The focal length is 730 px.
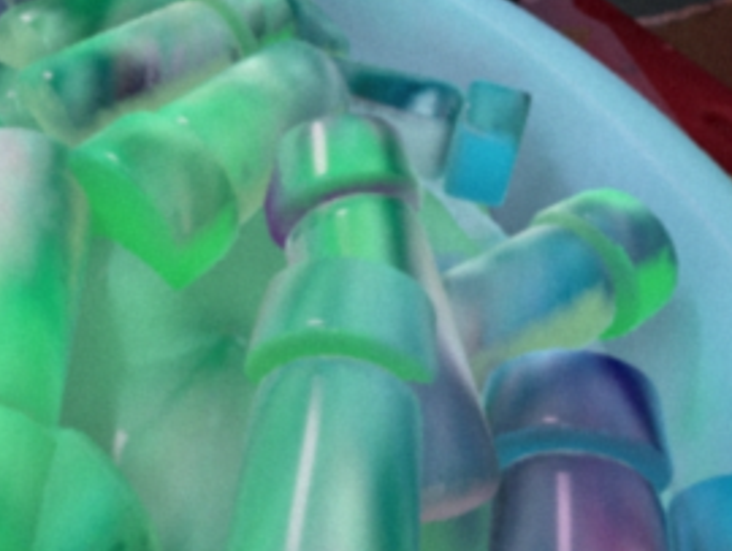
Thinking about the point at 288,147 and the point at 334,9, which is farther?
the point at 334,9

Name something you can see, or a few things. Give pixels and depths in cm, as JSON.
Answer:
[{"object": "small cylindrical container", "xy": [218, 145], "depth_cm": 8.8}]

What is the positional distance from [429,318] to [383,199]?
0.056 ft

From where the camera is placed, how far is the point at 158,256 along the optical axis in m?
0.08

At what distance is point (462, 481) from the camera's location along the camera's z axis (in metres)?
0.08

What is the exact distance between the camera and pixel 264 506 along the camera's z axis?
6.7 cm

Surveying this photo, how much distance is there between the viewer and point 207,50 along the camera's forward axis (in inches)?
4.42

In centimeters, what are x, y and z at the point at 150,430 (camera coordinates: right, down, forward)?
(-2.2, 1.6, 7.6)

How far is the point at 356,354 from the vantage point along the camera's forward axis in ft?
0.25

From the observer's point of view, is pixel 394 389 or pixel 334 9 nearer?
pixel 394 389

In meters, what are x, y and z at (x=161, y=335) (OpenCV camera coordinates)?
(-0.024, 0.007, 0.085)

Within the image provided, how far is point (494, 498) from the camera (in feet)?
0.28

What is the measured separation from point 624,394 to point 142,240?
0.06m

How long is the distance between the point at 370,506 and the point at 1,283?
0.04 meters

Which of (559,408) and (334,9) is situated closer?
(559,408)

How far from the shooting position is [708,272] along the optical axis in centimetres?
11.4

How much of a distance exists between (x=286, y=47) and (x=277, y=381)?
0.172 ft

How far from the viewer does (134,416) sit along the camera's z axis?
7.7 centimetres
